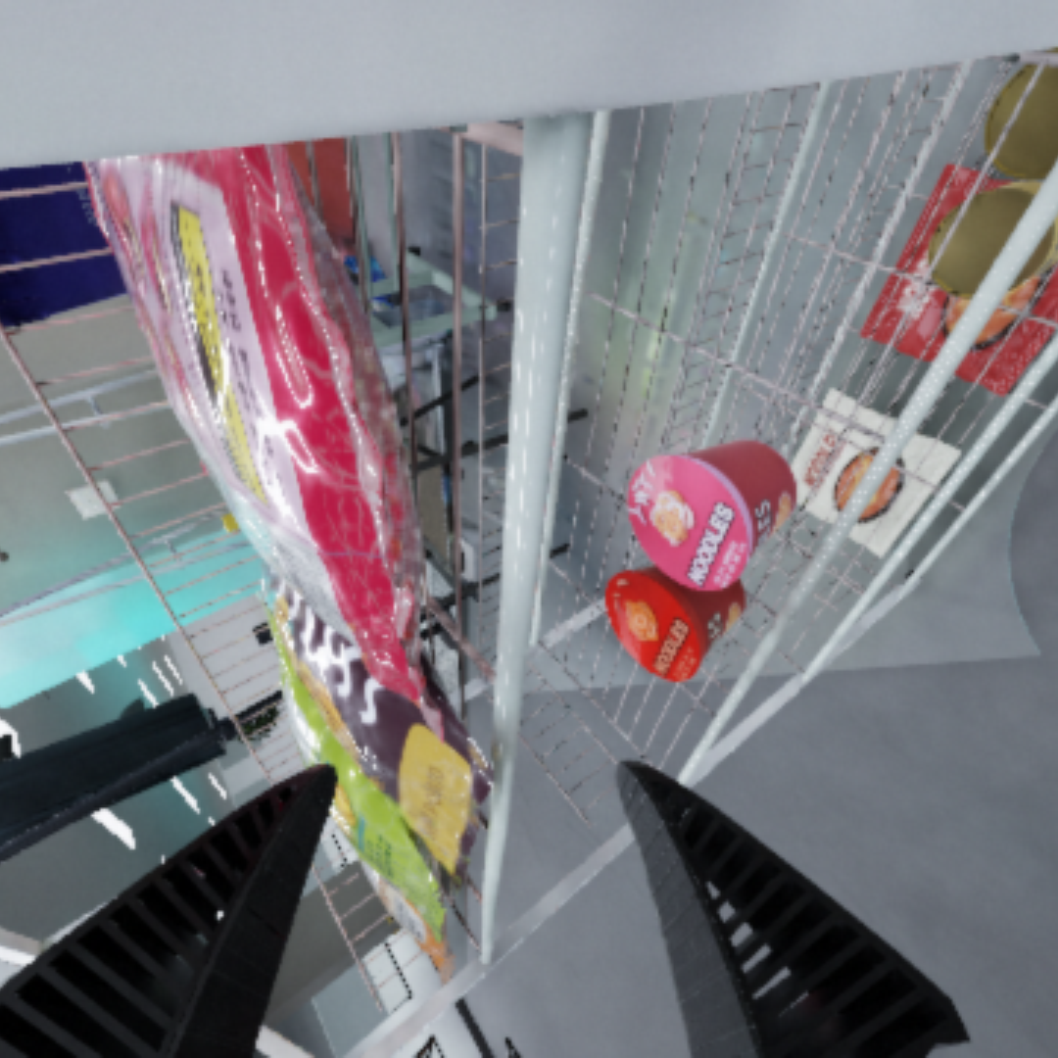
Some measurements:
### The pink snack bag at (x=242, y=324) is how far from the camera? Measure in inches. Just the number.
4.8

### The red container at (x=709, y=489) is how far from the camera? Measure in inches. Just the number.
13.4

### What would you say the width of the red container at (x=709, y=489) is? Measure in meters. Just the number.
0.105

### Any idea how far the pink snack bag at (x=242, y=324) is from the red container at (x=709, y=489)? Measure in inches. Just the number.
11.2

